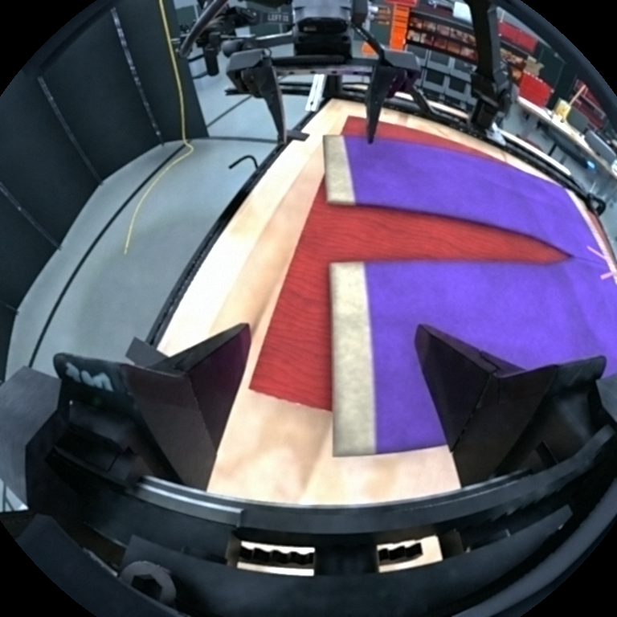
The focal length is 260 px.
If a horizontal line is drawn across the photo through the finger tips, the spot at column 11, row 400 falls below it.
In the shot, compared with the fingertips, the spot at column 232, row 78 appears higher.
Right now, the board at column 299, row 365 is 2 in from the gripper tips.
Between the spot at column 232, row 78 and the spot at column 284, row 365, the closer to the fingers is the spot at column 284, row 365.
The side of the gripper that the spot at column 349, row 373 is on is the right.
